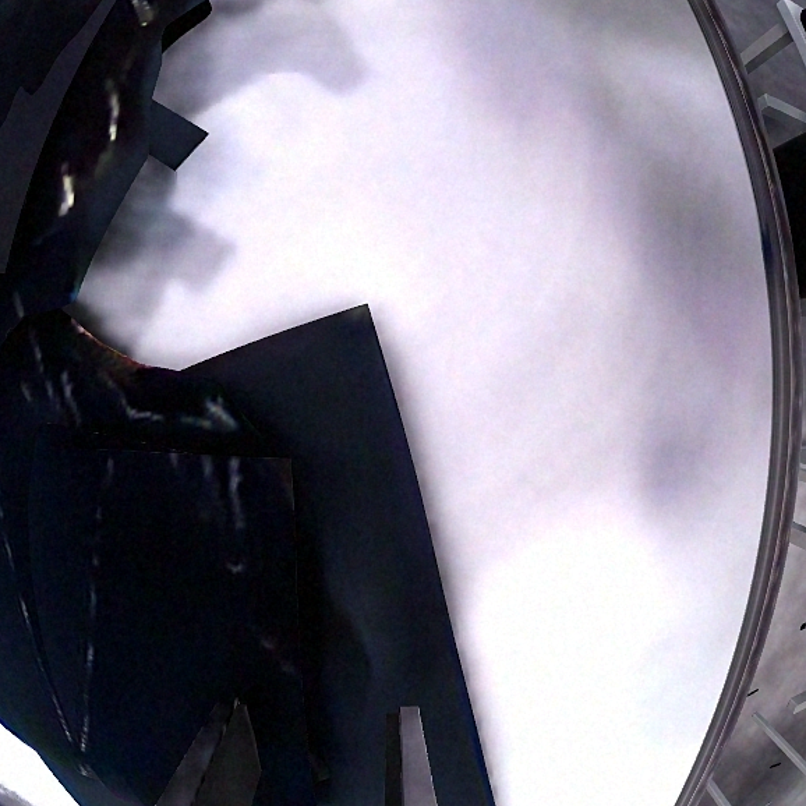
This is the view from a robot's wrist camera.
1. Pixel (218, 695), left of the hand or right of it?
left
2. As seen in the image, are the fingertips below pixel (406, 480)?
yes
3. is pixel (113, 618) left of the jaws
yes
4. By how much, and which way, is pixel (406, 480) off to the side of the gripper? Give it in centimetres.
right: 2.0 centimetres
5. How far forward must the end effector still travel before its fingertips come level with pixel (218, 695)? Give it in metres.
roughly 0.006 metres
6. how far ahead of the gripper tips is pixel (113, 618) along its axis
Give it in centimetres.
roughly 0.6 centimetres
